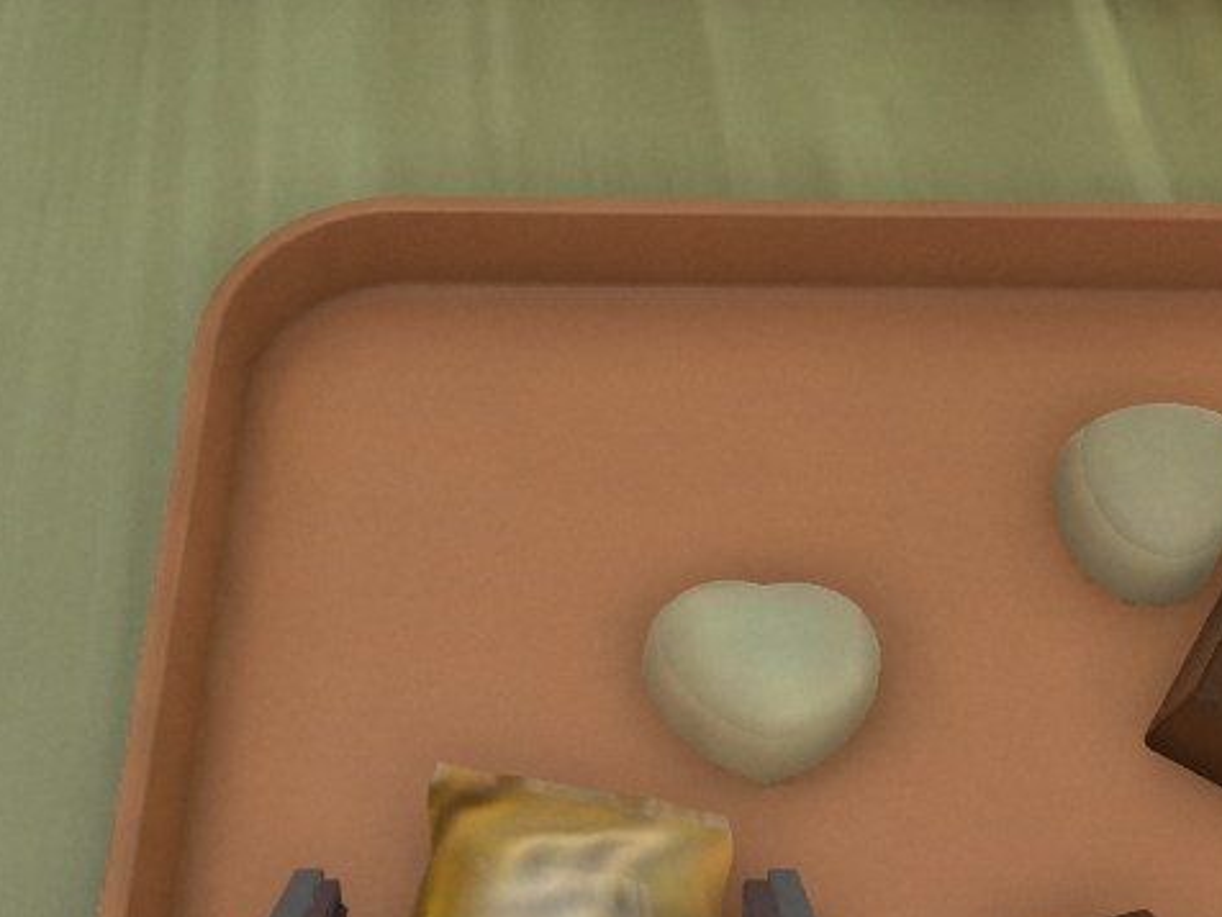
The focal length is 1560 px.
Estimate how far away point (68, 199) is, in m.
0.28
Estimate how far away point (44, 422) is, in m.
0.26
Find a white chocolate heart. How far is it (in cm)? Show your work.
Location: (1146, 497)
Opposite edges: (1092, 577), (1205, 408)
Size in the image = sqrt((1205 - 1092)^2 + (577 - 408)^2) = 203 px
Actual size: about 3.2 cm
Distance = focal length * actual size / size in the image = 1560 * 3.2 / 203 = 24.6 cm
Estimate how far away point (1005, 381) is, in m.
0.26
